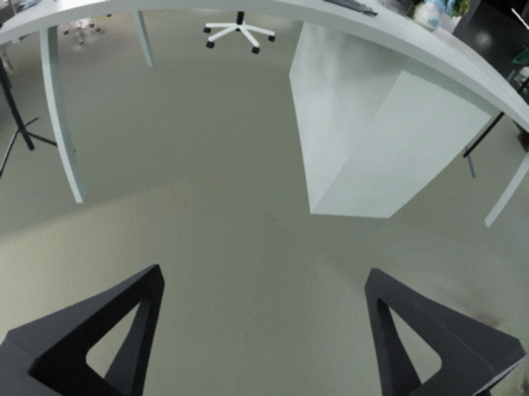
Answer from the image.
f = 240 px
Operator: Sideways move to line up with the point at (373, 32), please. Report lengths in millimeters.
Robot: 172 mm right, roughly.
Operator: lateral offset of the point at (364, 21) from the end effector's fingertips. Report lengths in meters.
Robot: From here, 0.163 m right.
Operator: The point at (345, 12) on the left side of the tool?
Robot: Nope
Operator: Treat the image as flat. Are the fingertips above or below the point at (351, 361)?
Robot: The fingertips appear above the point at (351, 361) in the image.
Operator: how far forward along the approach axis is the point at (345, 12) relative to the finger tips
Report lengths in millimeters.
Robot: The point at (345, 12): 343 mm.
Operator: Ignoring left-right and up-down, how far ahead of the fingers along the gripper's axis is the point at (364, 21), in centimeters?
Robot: 32.9 cm along the approach axis.
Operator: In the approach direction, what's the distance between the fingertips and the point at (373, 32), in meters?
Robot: The point at (373, 32) is 0.312 m ahead.
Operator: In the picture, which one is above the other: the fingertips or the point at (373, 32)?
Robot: In the picture, the point at (373, 32) is above the fingertips.
